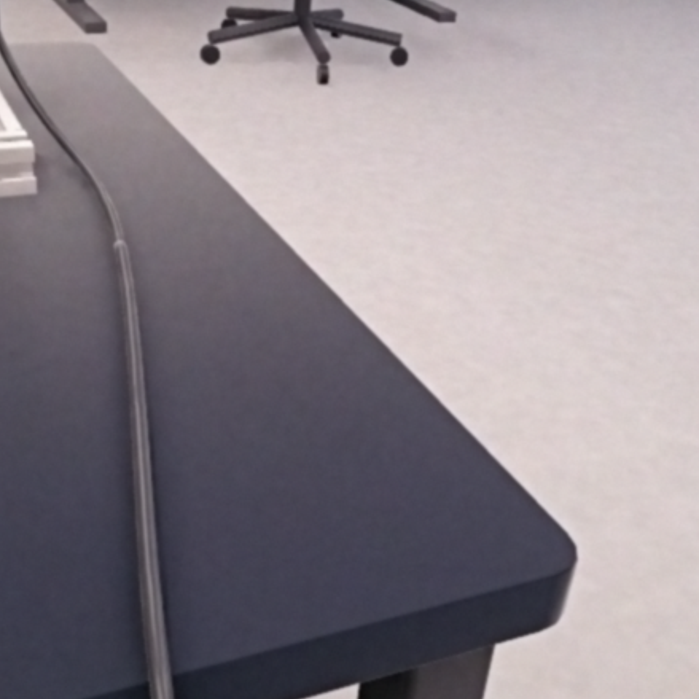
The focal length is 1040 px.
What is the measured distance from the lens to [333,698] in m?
1.042

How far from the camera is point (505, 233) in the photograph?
215.8 cm

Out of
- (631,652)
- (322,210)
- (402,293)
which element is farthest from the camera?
(322,210)

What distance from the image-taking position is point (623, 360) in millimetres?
1723

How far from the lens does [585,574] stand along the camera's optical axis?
1247mm

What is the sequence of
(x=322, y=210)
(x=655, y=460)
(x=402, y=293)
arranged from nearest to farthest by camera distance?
1. (x=655, y=460)
2. (x=402, y=293)
3. (x=322, y=210)

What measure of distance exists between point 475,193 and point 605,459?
1.016m

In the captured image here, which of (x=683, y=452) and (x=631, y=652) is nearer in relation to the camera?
(x=631, y=652)

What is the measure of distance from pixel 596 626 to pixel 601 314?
805 millimetres

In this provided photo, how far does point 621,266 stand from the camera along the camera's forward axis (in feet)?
6.750

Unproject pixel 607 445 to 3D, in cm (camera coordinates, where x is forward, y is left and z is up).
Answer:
(149.8, -36.5, -13.6)

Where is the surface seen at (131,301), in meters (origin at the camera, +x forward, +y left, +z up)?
(0.322, 0.068, 0.015)

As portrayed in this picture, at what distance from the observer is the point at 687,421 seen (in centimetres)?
157.4

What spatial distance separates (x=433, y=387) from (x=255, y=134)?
47.59 inches

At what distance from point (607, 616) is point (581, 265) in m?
0.992

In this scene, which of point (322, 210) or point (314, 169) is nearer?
point (322, 210)

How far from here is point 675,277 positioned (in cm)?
203.2

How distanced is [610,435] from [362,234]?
0.755 metres

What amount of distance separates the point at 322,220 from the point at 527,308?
0.498 m

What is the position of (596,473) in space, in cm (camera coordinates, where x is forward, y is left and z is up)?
(143.3, -33.5, -16.9)

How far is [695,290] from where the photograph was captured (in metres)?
1.988

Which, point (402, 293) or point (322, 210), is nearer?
point (402, 293)

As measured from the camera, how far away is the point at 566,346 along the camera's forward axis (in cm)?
174.9
